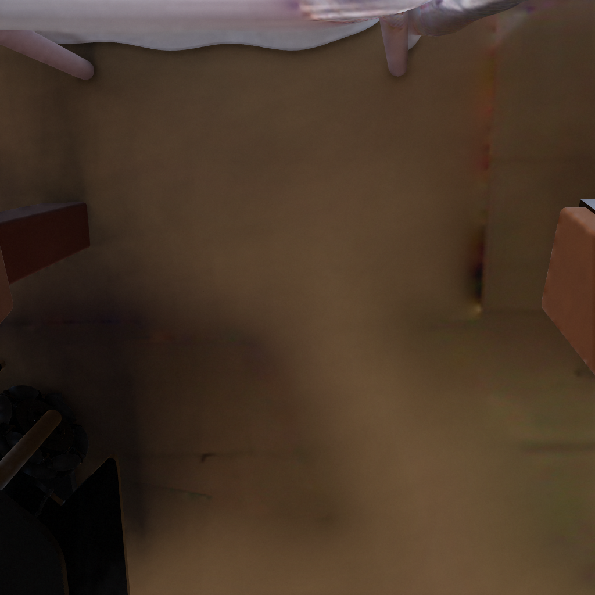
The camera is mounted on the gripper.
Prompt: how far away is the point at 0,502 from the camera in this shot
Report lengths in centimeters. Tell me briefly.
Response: The distance between the lens and the point at 0,502 is 55.7 cm.

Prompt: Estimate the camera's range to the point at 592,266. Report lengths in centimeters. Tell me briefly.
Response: In camera coordinates, the point at 592,266 has a depth of 7.3 cm.

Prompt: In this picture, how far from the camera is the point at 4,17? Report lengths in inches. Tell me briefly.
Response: The distance from the camera to the point at 4,17 is 15.1 in.

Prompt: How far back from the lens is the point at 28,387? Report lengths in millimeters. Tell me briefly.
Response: Relative to the camera, the point at 28,387 sits at a depth of 821 mm.

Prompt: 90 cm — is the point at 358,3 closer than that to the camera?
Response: yes

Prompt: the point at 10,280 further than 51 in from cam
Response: no

